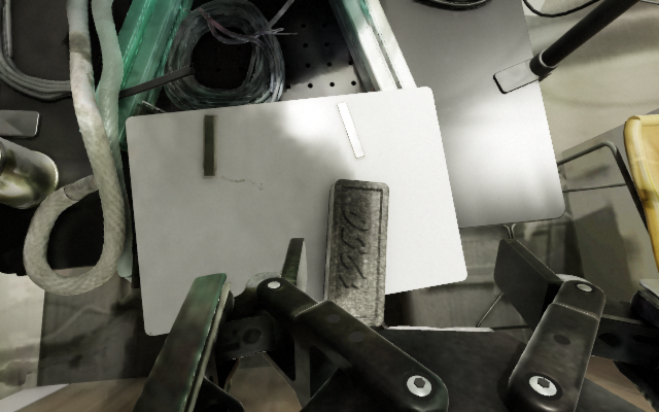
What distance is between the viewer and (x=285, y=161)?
34.0 centimetres

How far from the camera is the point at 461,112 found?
43.2 cm

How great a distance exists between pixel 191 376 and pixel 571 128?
183.0cm

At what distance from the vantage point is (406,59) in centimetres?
43.7

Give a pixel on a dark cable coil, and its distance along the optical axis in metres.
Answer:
[266, 48], 0.375 metres

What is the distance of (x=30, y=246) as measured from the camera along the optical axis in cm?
34.1

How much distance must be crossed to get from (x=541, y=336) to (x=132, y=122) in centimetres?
35.4

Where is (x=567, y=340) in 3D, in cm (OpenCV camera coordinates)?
(5.7, 3.2, 8.4)

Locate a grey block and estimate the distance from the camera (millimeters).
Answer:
(350, 238), 310 millimeters

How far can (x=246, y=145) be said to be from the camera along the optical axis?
337mm

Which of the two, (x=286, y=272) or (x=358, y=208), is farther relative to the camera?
(x=358, y=208)

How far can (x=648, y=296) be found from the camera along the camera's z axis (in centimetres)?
10.5

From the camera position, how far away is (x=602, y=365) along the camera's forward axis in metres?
1.030

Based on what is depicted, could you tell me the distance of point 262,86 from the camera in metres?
0.379

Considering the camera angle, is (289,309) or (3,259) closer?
(289,309)

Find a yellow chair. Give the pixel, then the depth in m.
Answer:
[648,155], 0.663 m

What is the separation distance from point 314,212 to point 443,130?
20.1 centimetres

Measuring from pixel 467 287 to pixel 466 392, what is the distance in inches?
54.68

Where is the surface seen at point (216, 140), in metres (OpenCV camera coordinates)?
(-0.107, -0.062, 0.334)

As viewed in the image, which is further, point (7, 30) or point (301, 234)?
point (7, 30)
